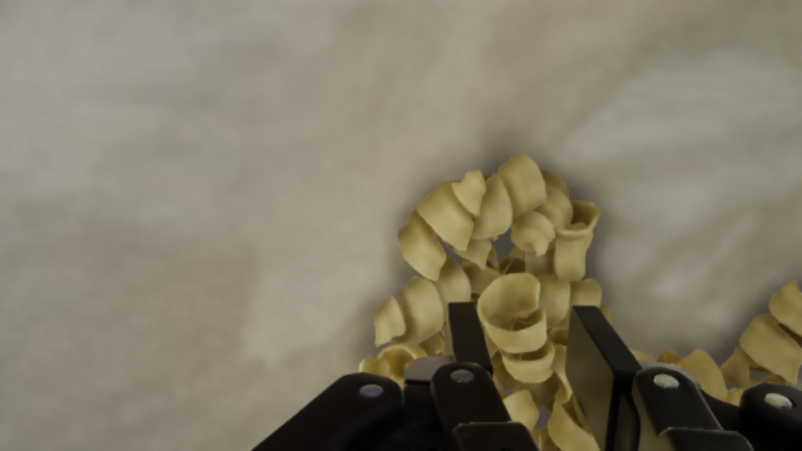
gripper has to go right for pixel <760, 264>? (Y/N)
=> Y.
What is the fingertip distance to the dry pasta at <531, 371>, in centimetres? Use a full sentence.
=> Measured from the fingertips, the dry pasta at <531, 371> is 3.6 cm away.
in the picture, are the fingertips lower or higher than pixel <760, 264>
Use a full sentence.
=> In the picture, the fingertips appear lower than pixel <760, 264>.
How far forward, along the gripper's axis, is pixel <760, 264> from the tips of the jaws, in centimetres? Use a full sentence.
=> To be level with pixel <760, 264>, the gripper must still advance 4.3 cm.
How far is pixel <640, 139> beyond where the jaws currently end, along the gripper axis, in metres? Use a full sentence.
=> Along the tool axis, pixel <640, 139> sits beyond the tool tip by 0.054 m.
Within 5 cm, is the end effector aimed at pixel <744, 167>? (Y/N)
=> N.
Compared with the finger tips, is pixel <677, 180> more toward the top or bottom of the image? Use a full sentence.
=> Pixel <677, 180> is nearer the top of the image than the finger tips.
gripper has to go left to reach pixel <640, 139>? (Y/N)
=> N.
